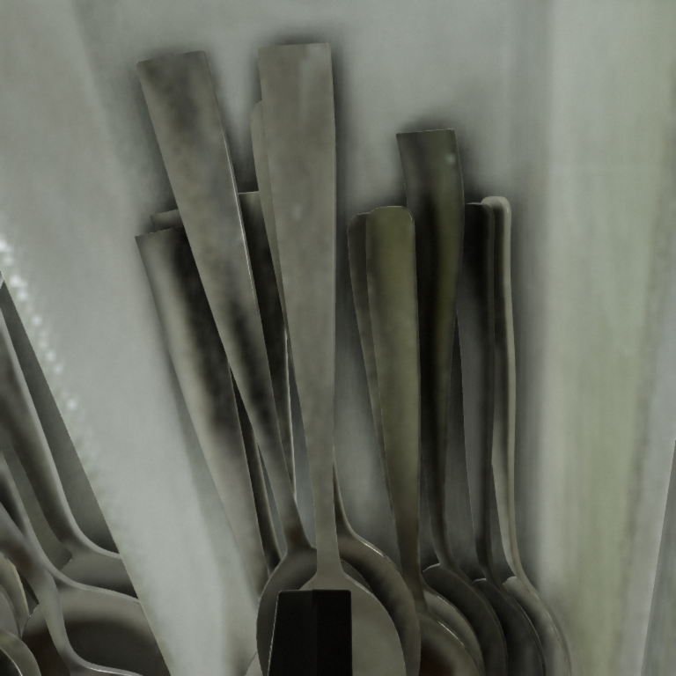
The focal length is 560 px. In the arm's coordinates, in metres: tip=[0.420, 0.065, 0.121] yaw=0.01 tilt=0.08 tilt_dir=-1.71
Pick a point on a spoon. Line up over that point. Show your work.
Spoon: at (219, 260)
Where the gripper would land: (324, 464)
Offset right in the picture ≈ -0.026 m
Offset up in the picture ≈ 0.046 m
Picture right, in the arm's axes = (cos(yaw), sin(yaw)) = (cos(0.01), sin(0.01)) = (1.000, 0.010)
Picture up, in the arm's axes = (-sin(yaw), cos(yaw)) = (-0.010, 1.000)
Move = offset right × picture right + offset up × picture up = -0.026 × (1.000, 0.010) + 0.046 × (-0.010, 1.000) = (-0.026, 0.046) m
Goal = tip + move = (0.420, 0.065) + (-0.026, 0.046) = (0.394, 0.111) m
Length of the move = √((-0.026)² + 0.046²) = 0.053 m
Lined up before moving (within 0.02 m)? 0.053 ≥ 0.02, so no
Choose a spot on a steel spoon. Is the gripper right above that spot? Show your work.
Steel spoon: at (301, 80)
Where the gripper would land: (324, 464)
Offset right in the picture ≈ -0.005 m
Offset up in the picture ≈ 0.086 m
Picture right, in the arm's axes = (cos(yaw), sin(yaw)) = (cos(0.01), sin(0.01)) = (1.000, 0.010)
Picture up, in the arm's axes = (-sin(yaw), cos(yaw)) = (-0.010, 1.000)
Move = offset right × picture right + offset up × picture up = -0.005 × (1.000, 0.010) + 0.086 × (-0.010, 1.000) = (-0.006, 0.086) m
Goal = tip + move = (0.420, 0.065) + (-0.006, 0.086) = (0.414, 0.151) m
Length of the move = √((-0.006)² + 0.086²) = 0.086 m
Lined up (within 0.02 m)? 0.086 ≥ 0.02, so no
